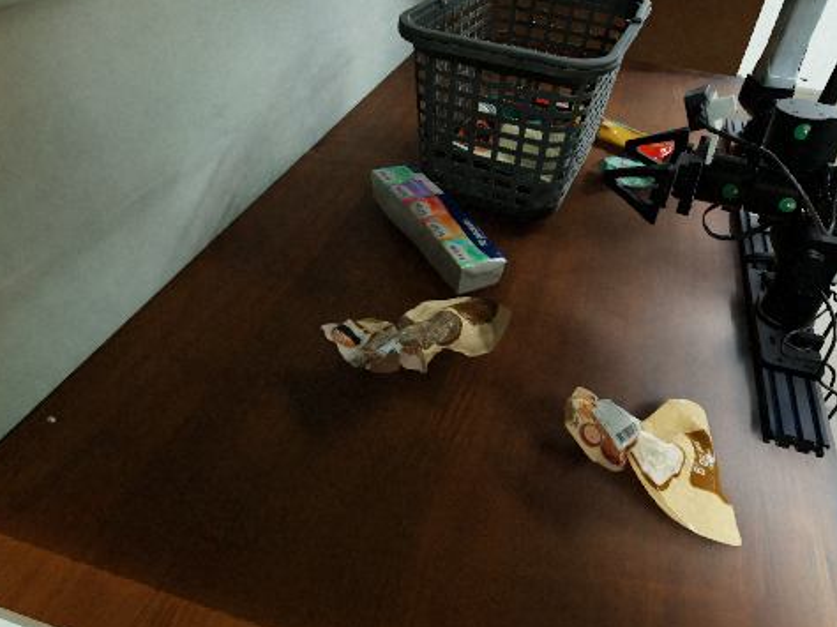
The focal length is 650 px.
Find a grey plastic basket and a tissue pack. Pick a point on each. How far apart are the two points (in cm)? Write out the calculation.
Grey plastic basket: pixel (601, 73), depth ≈ 80.3 cm
Tissue pack: pixel (456, 262), depth ≈ 83.1 cm
Difference in the image plane ≈ 29.4 cm
Depth difference = 83.1 − 80.3 = 2.8 cm
Distance = √(difference in the image plane² + depth difference²) = √(29.4² + 2.8²) = 29.5 cm
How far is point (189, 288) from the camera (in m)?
0.83
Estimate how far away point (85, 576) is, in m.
0.53
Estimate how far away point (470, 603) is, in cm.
54.1
